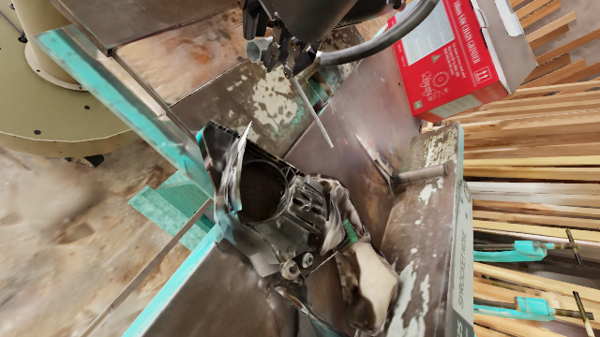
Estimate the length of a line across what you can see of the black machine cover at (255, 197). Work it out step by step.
Physical span ≈ 19.6 cm
Edge pixels: (198, 145), (312, 250)
Apparent span = √((312 − 198)² + (250 − 145)²) = 155 px
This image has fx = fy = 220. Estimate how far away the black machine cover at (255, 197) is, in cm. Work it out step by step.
Distance = focal length × physical span ÷ apparent span = 220 × 19.6 ÷ 155 = 27.8 cm
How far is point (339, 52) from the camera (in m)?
0.406
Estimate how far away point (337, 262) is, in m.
0.363
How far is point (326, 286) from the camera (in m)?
0.341
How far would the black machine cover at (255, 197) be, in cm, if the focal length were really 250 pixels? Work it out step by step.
Distance = focal length × physical span ÷ apparent span = 250 × 19.6 ÷ 155 = 31.6 cm
